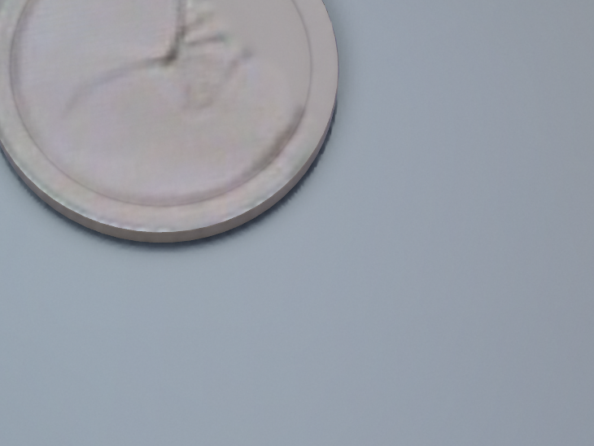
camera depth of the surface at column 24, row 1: 0.320 m
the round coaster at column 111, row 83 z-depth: 0.317 m
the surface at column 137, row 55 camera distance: 0.319 m
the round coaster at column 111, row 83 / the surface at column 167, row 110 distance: 0.014 m
